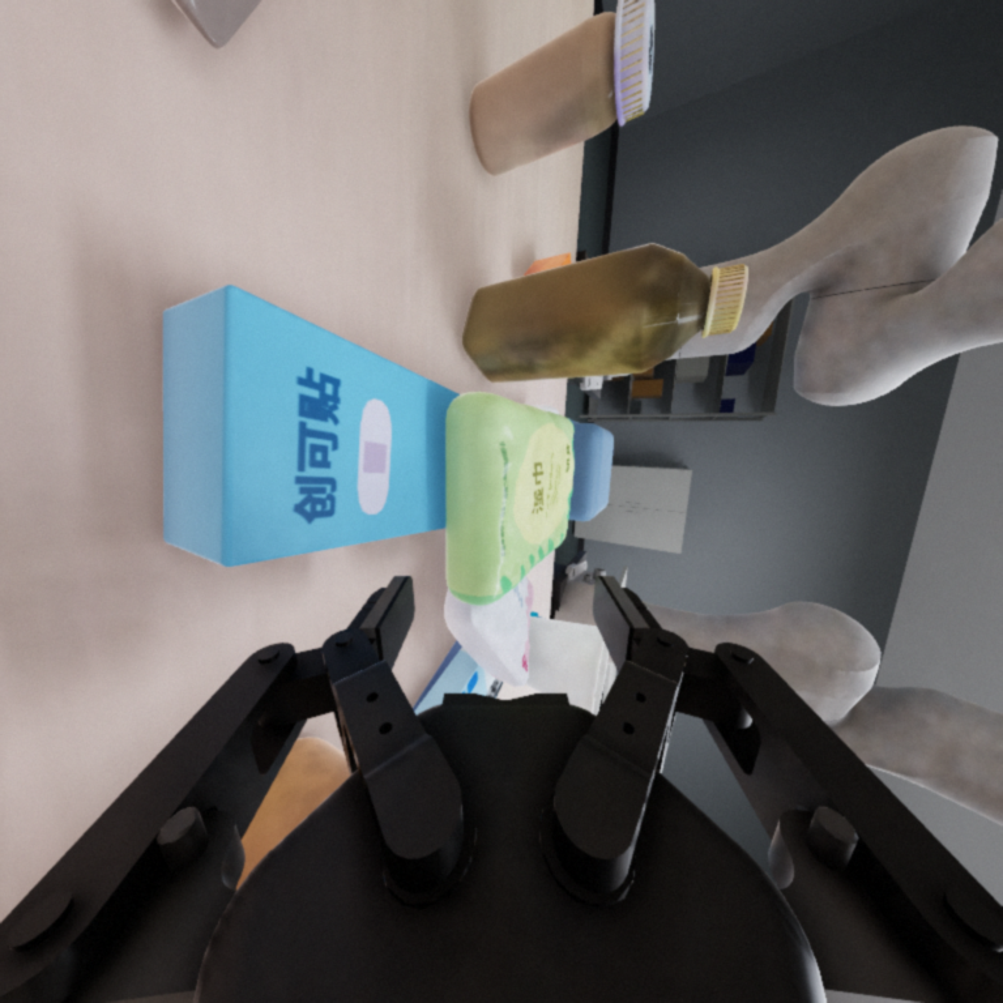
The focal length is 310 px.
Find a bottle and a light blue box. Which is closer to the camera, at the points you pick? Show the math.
Bottle: pixel (540, 124), depth ≈ 19.6 cm
Light blue box: pixel (270, 479), depth ≈ 9.0 cm
Compare the depths: 9.0 < 19.6
Closer: light blue box
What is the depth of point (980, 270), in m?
0.251
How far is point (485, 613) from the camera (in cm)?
19.2
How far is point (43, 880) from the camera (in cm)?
4.6
